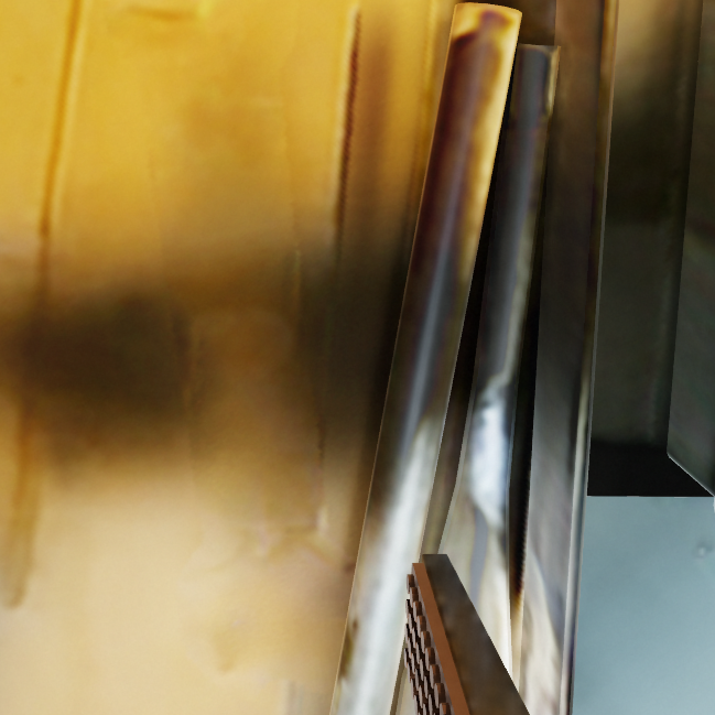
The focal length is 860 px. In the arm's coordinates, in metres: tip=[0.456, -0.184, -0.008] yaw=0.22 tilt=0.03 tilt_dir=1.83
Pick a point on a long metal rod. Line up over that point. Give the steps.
Long metal rod: pixel (391, 533)
Where the gripper would land: (211, 509)
Offset right in the image ≈ 0.038 m
Offset up in the image ≈ 0.001 m
Image right, in the arm's axes = (cos(yaw), sin(yaw)) = (cos(0.22), sin(0.22)) = (0.976, 0.218)
Image up, in the arm's axes = (-sin(yaw), cos(yaw)) = (-0.218, 0.976)
Move = offset right × image right + offset up × image up = 0.038 × (0.976, 0.218) + 0.001 × (-0.218, 0.976) = (0.037, 0.009) m
Target = tip + move = (0.456, -0.184) + (0.037, 0.009) = (0.493, -0.175) m
Length of the move = √(0.037² + 0.009²) = 0.038 m
Lined up to begin with (within 0.02 m)? 0.038 ≥ 0.02, so no
